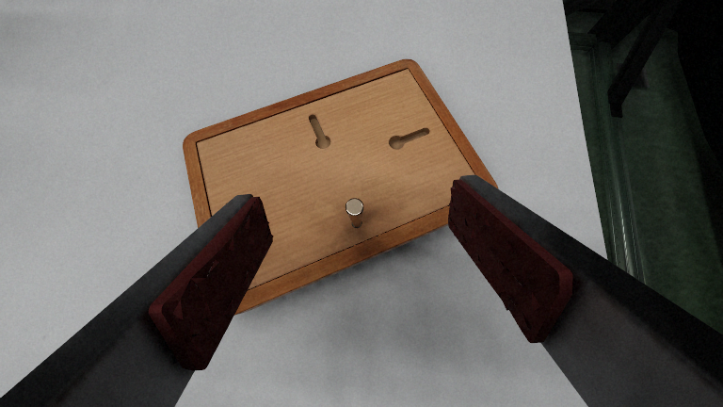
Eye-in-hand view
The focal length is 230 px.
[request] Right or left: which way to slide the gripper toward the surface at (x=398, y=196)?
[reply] right
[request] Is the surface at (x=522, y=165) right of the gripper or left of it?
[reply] right
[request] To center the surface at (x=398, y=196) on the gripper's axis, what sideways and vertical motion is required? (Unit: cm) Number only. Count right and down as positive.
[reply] [2.5, 2.2]
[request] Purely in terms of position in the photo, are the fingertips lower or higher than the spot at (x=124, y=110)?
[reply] lower
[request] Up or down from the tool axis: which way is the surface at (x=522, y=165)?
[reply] down
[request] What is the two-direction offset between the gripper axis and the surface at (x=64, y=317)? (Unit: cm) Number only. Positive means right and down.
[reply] [-18.1, 9.1]
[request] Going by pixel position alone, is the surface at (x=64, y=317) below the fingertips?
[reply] yes
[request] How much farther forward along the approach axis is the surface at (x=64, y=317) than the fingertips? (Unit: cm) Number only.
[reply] 3.6
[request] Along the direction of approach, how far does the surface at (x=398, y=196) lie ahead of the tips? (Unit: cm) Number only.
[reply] 5.8
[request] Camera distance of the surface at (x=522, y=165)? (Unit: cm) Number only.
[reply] 16.2
